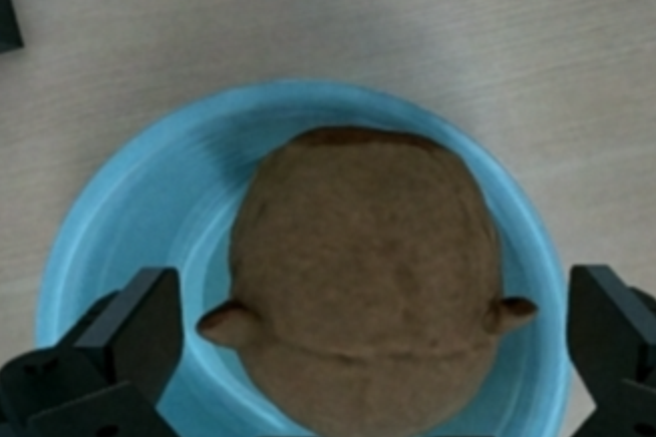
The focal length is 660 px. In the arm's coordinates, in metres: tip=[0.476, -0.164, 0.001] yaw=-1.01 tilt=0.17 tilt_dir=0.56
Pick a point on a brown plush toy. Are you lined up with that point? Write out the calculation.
Brown plush toy: pixel (360, 287)
Where the gripper would land: (373, 257)
Error right in the image ≈ -0.004 m
Error up in the image ≈ -0.008 m
Image right, in the arm's axes = (cos(yaw), sin(yaw)) = (cos(-1.01), sin(-1.01)) = (0.532, -0.847)
Image up, in the arm's axes = (-sin(yaw), cos(yaw)) = (0.847, 0.532)
Move = error right · image right + error up · image up = -0.004 · (0.532, -0.847) + (-0.008) · (0.847, 0.532) = (-0.009, -0.001) m
New position = tip + move = (0.476, -0.164) + (-0.009, -0.001) = (0.467, -0.165) m
Length of the move = √((-0.009)² + (-0.001)²) = 0.009 m
Lined up (within 0.02 m)? 0.009 < 0.02, so yes
